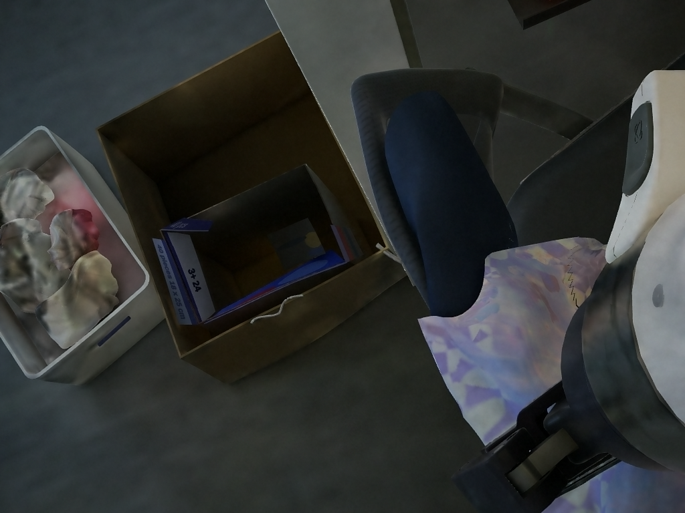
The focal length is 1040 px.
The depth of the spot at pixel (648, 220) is 0.308m.
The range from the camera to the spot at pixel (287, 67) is 1.827m.
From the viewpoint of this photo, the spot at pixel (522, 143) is 1.397m away.
